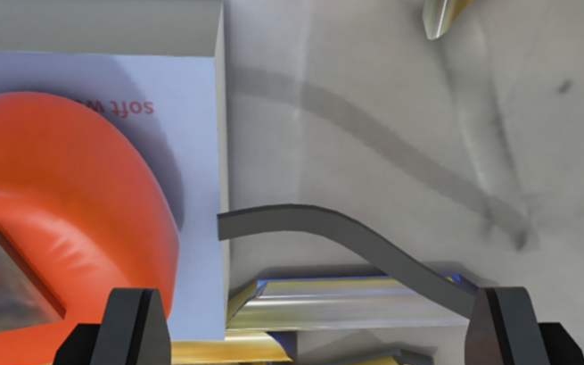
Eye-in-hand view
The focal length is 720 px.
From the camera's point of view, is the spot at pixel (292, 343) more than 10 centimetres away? yes
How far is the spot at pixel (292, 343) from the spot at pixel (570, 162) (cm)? about 13.4 centimetres
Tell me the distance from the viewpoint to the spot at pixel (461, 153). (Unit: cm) about 23.6 centimetres
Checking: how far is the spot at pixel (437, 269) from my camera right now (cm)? about 27.8 centimetres
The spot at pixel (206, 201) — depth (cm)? about 20.8 centimetres
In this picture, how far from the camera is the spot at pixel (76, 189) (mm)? about 162 millimetres
